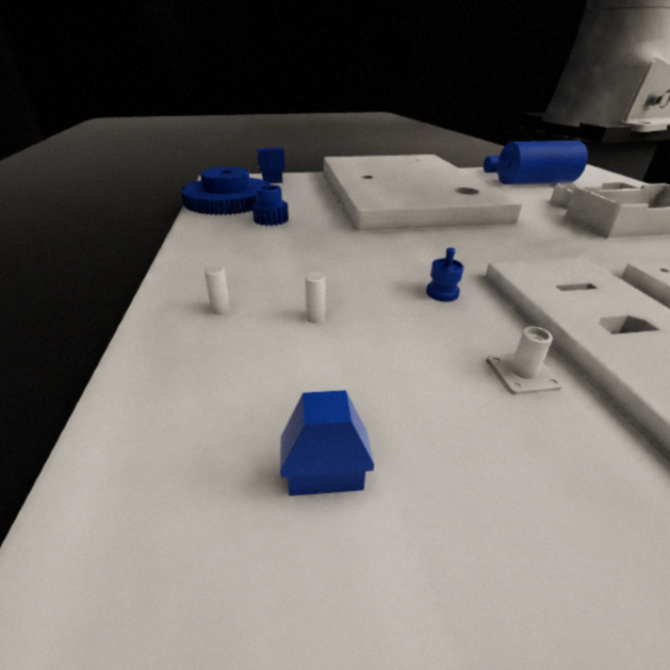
Tell me how much more distant the large blue gear at <222, 188> is than pixel <494, 546>. Measure in millimeters. Digits only. 167
Report the depth value at the blue thick cylinder at <513, 166>. Measure in millimeters. Digits only. 306
What's the depth to pixel <565, 436> (millimeters)? Digits only. 110
I wonder if the blue rectangular block at <276, 164> is further away from the camera than the blue house-shaped block at <316, 442>. yes
Find which of pixel <658, 330> and pixel <218, 522> lies farther from the camera. pixel <658, 330>
From the camera, how far is pixel <134, 120> (millimeters)? Digits only. 662
Which is nearer to the camera, would you say: pixel <425, 640> or pixel <375, 497>? pixel <425, 640>
dist the blue house-shaped block at <316, 442> to pixel <134, 120> (millimeters)? Digits only. 796
